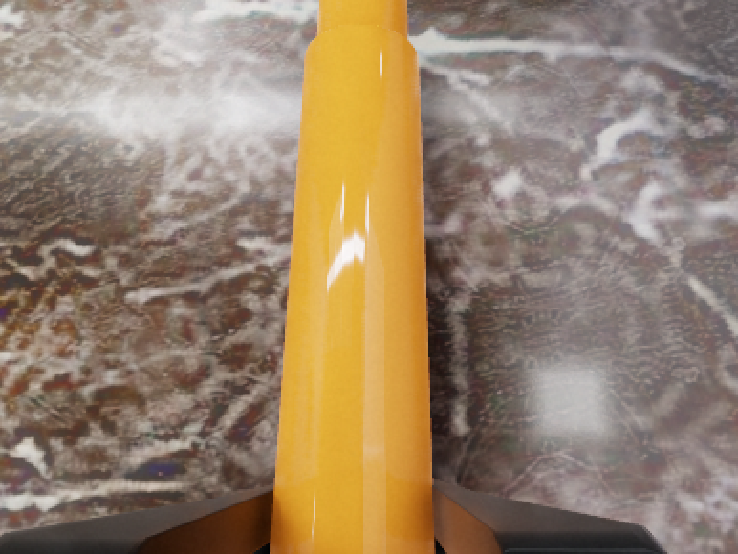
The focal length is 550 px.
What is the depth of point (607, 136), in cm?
17.3
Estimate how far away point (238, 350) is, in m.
0.165
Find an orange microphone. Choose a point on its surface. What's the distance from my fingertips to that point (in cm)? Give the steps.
Where the fingertips would meet: pixel (357, 509), depth ≈ 13.1 cm
Orange microphone: pixel (327, 405), depth ≈ 10.8 cm
Forward = object depth − fingertip depth = 10.8 − 13.1 = -2.3 cm
Right of the fingertips ≈ -0.4 cm
Down from the fingertips ≈ -3.3 cm
Straight-line distance = √(forward² + right² + down²) = √((-2.3)² + (-0.4)² + (-3.3)²) = 4.0 cm
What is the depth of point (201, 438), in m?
0.162
